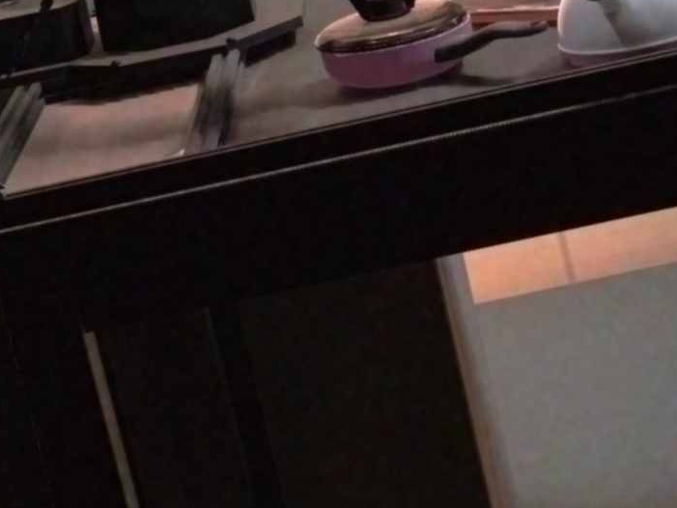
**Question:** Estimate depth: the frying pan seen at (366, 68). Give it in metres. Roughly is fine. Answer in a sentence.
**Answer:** The frying pan seen at (366, 68) has a depth from the camera of 2.0 m.

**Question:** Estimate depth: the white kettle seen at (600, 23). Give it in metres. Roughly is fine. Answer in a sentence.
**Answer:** The white kettle seen at (600, 23) has a depth from the camera of 1.9 m.

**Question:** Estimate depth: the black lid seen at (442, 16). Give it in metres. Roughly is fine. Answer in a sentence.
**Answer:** The black lid seen at (442, 16) has a depth from the camera of 2.0 m.

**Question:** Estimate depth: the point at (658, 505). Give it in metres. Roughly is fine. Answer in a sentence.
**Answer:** The point at (658, 505) has a depth from the camera of 3.2 m.

